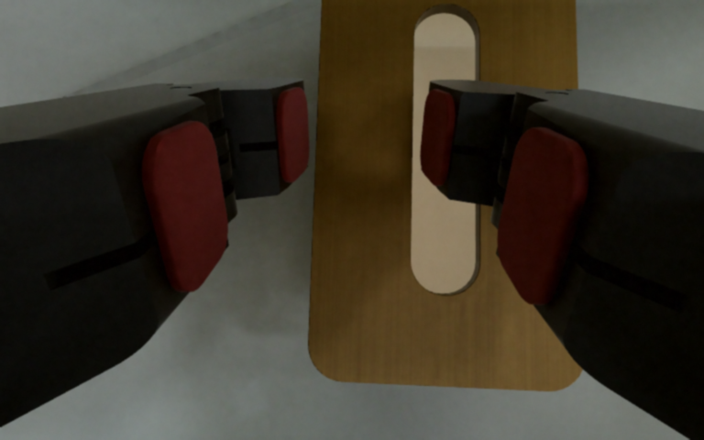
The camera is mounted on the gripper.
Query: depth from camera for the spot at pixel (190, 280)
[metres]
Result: 0.074 m.
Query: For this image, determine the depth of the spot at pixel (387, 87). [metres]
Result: 0.172 m.
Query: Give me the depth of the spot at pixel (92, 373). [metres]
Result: 0.062 m.
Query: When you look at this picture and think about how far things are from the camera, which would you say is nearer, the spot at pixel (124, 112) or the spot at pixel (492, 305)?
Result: The spot at pixel (124, 112).
